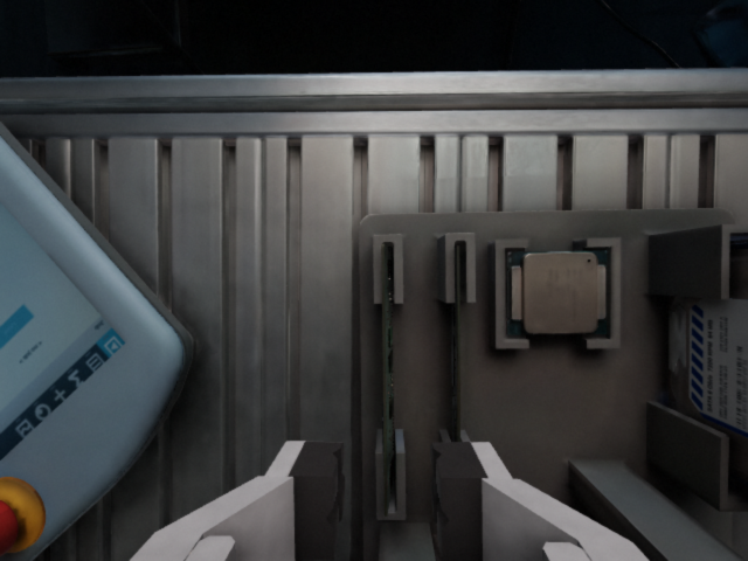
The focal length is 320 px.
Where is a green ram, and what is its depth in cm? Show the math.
Pixel: (385, 257)
Edges: (386, 246), (388, 509)
Span in pixels = √((388 - 386)² + (509 - 246)²) = 263 px
Actual span ≈ 13.4 cm
Depth = focal length × actual span / span in pixels = 320 × 13.4 / 263 = 16.3 cm
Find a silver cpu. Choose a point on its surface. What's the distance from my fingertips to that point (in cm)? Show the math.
Where the fingertips would meet: pixel (387, 465), depth ≈ 8.5 cm
Silver cpu: pixel (552, 286), depth ≈ 16.7 cm
Forward = object depth - fingertip depth = 16.7 - 8.5 = 8.2 cm
Right of the fingertips ≈ 8.9 cm
Down from the fingertips ≈ -4.6 cm
Straight-line distance = √(forward² + right² + down²) = √(8.2² + 8.9² + (-4.6)²) = 12.9 cm
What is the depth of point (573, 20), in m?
0.987
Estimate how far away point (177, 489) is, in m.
0.200
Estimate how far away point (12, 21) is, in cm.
105.1
